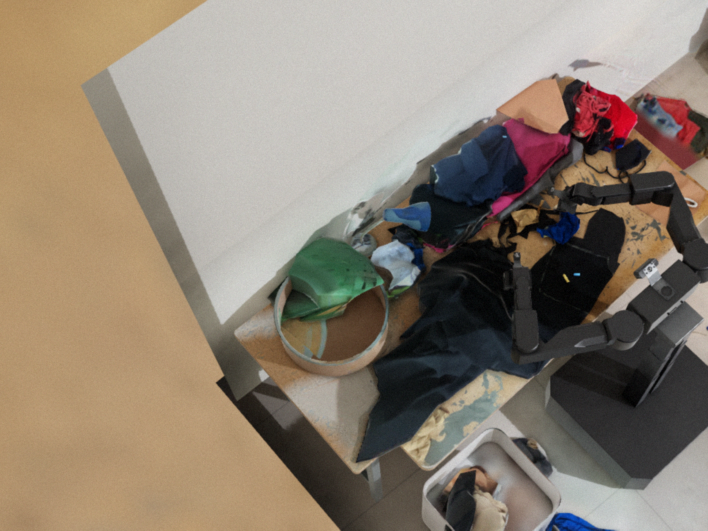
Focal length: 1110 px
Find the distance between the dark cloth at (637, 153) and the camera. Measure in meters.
Roughly 4.67 m from the viewpoint.
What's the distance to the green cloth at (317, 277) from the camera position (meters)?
Estimated at 4.31 m.
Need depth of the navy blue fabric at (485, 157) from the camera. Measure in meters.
Roughly 4.49 m from the viewpoint.
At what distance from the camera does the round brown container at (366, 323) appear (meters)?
It's about 4.43 m away.
